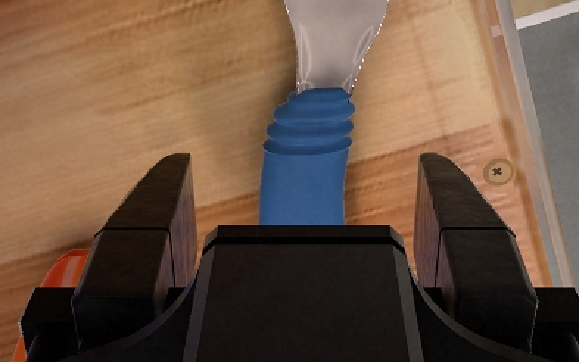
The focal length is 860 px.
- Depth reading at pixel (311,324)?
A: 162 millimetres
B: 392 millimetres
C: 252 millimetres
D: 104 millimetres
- D
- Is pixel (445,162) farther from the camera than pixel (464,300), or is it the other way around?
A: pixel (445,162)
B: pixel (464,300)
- A
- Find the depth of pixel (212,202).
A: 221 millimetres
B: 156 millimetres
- A
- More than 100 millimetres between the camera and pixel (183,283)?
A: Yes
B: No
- A
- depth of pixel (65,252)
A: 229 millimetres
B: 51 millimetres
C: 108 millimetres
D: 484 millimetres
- A
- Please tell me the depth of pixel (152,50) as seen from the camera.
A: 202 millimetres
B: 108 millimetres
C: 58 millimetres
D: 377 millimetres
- A
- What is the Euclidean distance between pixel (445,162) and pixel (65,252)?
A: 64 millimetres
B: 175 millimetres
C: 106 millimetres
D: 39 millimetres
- C
